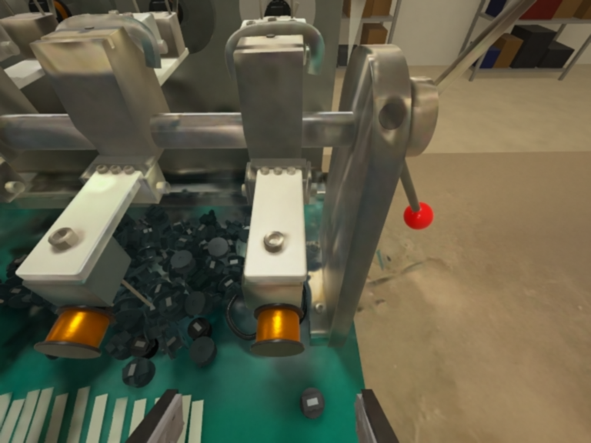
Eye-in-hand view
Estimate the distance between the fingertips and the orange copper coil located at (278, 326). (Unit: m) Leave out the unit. 0.036
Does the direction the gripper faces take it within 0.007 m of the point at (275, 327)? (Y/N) N.
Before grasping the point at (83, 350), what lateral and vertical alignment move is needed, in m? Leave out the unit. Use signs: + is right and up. -0.098, 0.005
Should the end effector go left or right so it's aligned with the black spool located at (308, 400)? right
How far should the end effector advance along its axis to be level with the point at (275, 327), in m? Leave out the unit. 0.031
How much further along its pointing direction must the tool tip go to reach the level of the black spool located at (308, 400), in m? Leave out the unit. 0.180
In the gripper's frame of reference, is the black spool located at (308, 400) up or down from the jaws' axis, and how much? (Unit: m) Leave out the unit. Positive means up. -0.144
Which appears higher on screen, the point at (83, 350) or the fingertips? The point at (83, 350).
